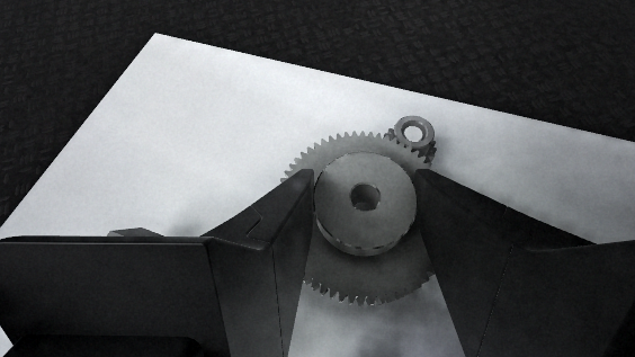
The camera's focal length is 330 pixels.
- camera to pixel (236,29) distance pls
In cm, please. Digits only.
= 19.7
- In this image, is pixel (414,322) over 6.4 centimetres away from the camera?
= Yes.
- Compute the depth of pixel (604,196) in camera coordinates. In cm, please. Digits only.
= 13.4
- How much distance separates the camera from pixel (410,214) in cm? Digits only.
= 10.1
- If I drew a straight line from pixel (410,214) to pixel (414,322), how long would it be in cm? Digits only.
= 4.4
- What's the depth of pixel (617,345) in this frame in cm? Digits only.
= 4.0
